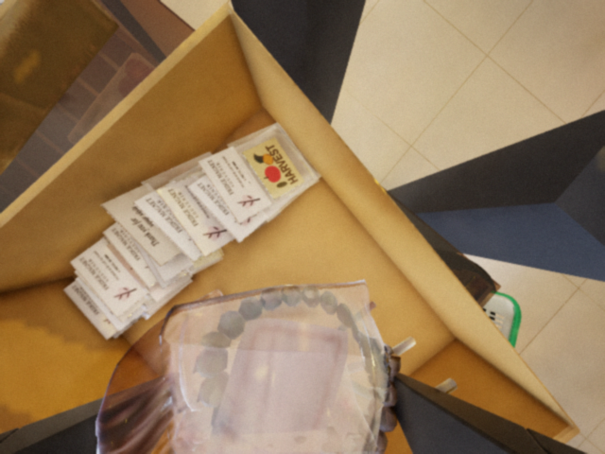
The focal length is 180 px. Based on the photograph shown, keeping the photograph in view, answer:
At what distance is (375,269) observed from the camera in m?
0.180

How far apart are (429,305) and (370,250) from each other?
0.078 meters

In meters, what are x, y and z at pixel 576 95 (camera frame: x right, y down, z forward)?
(1.436, -0.692, 0.969)

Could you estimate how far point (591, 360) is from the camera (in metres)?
1.015

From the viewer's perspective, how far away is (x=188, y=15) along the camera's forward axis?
0.967 meters

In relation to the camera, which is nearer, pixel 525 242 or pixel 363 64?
pixel 525 242

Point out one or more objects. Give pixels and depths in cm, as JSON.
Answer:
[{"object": "magnet packet", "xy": [214, 200], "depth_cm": 15.0}]

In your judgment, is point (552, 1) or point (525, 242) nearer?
point (525, 242)

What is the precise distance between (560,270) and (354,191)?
348 millimetres

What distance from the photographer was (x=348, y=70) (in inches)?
38.25

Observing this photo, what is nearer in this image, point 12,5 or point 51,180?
point 51,180

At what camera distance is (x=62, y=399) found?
0.131 meters

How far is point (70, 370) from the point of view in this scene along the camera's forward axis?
0.468 feet

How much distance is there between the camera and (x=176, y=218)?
141mm

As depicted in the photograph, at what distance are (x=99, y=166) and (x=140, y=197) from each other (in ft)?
0.097

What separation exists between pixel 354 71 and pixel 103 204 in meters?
1.233

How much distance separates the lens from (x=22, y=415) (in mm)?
116

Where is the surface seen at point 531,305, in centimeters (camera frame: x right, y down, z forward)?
(124.9, 42.5, 100.6)
